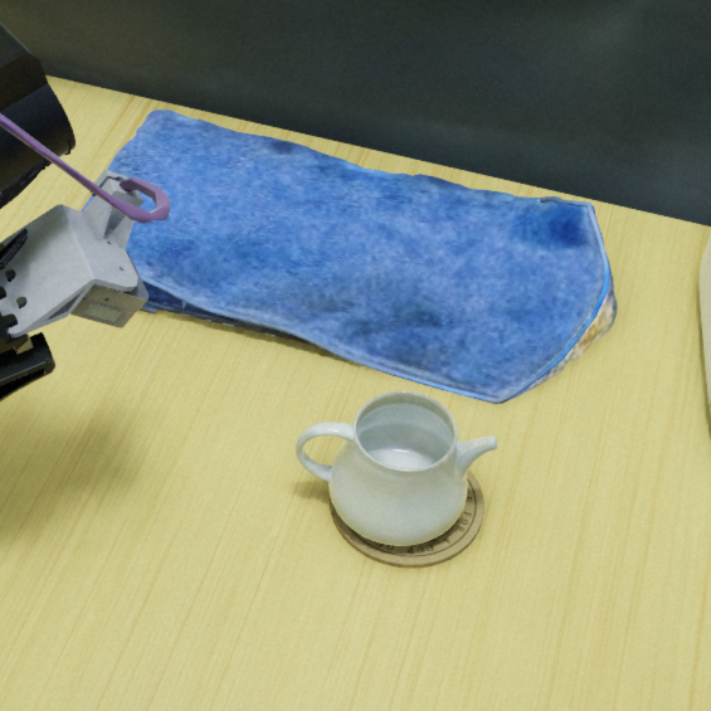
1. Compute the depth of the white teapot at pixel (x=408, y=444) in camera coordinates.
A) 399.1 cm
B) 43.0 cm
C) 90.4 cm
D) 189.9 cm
C)
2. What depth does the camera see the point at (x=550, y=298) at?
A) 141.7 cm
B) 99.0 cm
B)
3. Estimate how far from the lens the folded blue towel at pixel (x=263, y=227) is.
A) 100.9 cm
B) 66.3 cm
A)
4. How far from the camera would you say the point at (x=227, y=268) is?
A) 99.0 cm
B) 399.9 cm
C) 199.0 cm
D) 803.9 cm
A)
